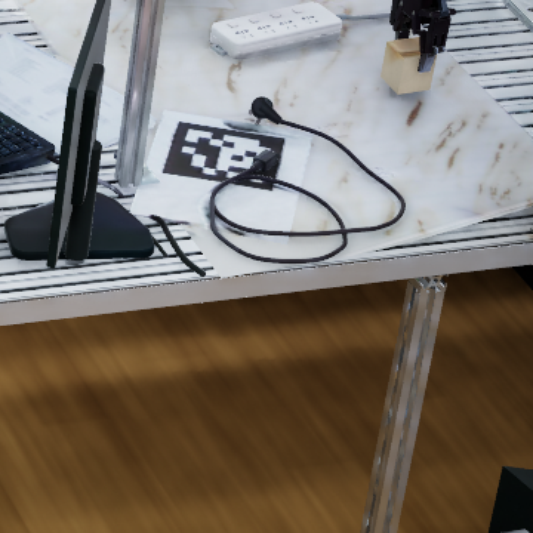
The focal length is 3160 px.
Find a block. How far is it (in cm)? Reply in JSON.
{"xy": [406, 52], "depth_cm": 468.8}
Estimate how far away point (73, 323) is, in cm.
549.3
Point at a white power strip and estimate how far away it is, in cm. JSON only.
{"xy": [289, 34], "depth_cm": 479.7}
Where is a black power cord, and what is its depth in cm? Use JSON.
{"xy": [259, 108], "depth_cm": 456.3}
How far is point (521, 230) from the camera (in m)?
4.42
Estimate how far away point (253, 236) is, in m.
4.33
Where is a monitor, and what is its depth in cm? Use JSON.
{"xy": [82, 219], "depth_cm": 416.9}
